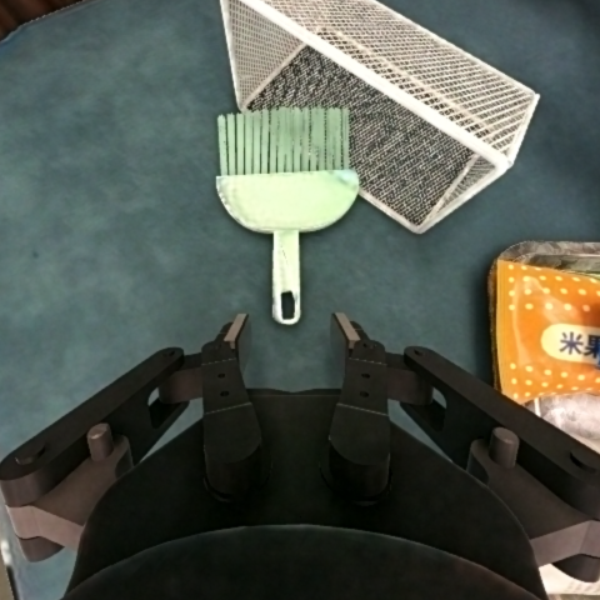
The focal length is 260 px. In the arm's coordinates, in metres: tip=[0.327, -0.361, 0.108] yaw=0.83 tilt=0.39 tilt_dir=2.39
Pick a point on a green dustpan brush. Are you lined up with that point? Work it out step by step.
Green dustpan brush: at (275, 195)
Going straight down, the gripper lands at: (289, 328)
Gap right in the image: about -0.011 m
Gap up in the image: about 0.109 m
Image right, in the arm's axes = (cos(yaw), sin(yaw)) = (cos(0.83), sin(0.83)) = (0.675, 0.738)
Image up, in the arm's axes = (-sin(yaw), cos(yaw)) = (-0.738, 0.675)
Move = gap right * image right + gap up * image up = -0.011 * (0.675, 0.738) + 0.109 * (-0.738, 0.675) = (-0.088, 0.065) m
Target = tip + move = (0.327, -0.361) + (-0.088, 0.065) = (0.239, -0.296) m
Length of the move = sqrt((-0.088)^2 + 0.065^2) = 0.109 m
Lined up (within 0.02 m)? 0.109 >= 0.02, so no
